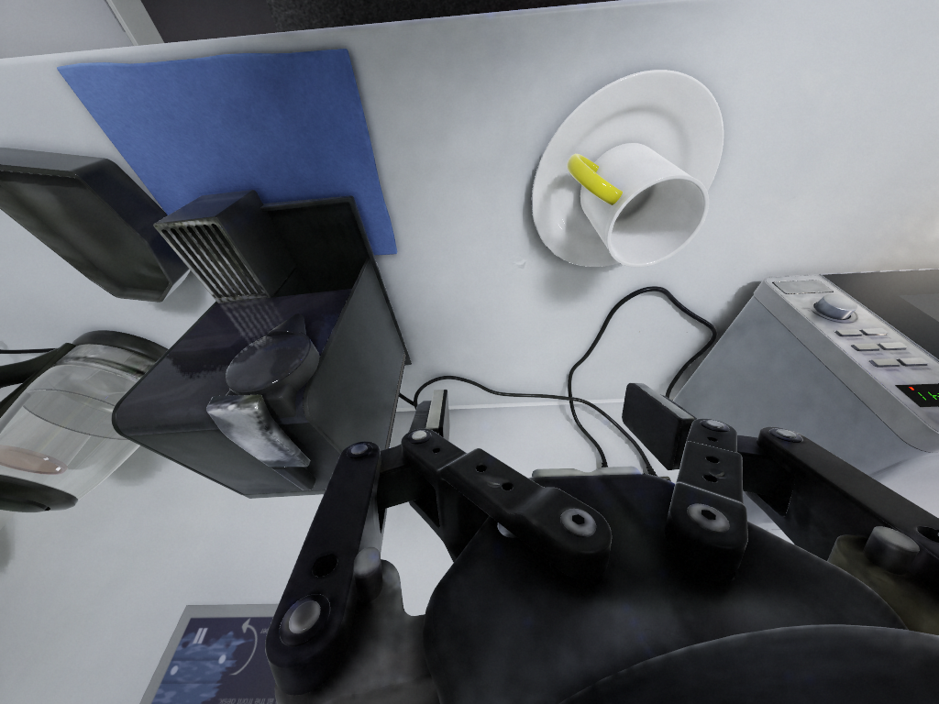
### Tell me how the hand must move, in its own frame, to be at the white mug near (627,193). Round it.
10 centimeters right, 12 centimeters up, 13 centimeters forward

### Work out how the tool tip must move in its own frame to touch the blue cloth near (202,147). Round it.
30 centimeters left, 17 centimeters up, 22 centimeters forward

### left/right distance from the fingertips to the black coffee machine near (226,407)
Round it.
20 centimeters left

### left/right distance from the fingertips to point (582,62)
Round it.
7 centimeters right

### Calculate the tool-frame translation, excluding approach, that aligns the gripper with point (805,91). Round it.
29 centimeters right, 21 centimeters up

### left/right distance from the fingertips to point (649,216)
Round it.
17 centimeters right

